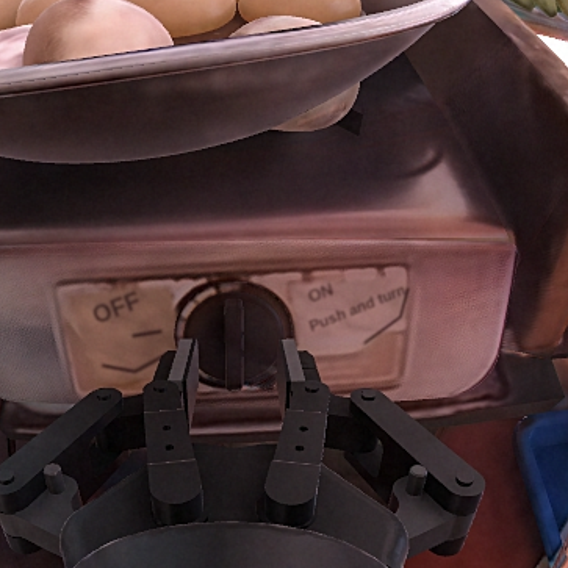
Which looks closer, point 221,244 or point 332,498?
point 332,498

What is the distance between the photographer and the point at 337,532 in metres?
0.10

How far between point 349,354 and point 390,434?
0.11m

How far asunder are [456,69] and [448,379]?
0.648ft

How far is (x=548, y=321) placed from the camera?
0.28 meters

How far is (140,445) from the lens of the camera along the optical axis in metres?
0.16

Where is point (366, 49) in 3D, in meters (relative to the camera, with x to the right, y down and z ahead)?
(0.030, -0.080, 0.157)

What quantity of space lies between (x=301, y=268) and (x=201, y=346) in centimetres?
6.0

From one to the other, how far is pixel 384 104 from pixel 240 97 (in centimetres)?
18.5

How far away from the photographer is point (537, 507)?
1.049ft

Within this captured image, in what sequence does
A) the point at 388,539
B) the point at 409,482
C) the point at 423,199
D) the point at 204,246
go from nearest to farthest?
1. the point at 388,539
2. the point at 409,482
3. the point at 204,246
4. the point at 423,199

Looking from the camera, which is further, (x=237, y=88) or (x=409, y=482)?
(x=237, y=88)

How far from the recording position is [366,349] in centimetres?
24.6

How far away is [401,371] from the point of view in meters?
0.25

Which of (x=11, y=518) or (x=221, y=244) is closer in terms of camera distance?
(x=11, y=518)

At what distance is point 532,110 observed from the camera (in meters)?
0.21

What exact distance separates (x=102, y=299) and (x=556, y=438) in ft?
1.23

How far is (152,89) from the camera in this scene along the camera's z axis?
0.437ft

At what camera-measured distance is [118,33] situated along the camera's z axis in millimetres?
187

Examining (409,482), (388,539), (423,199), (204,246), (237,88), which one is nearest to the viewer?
(388,539)

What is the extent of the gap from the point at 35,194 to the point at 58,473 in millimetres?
169

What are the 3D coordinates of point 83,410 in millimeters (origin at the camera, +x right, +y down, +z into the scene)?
(-62, 40, 144)

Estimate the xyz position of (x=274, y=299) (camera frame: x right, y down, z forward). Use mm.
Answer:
(-4, 7, 230)
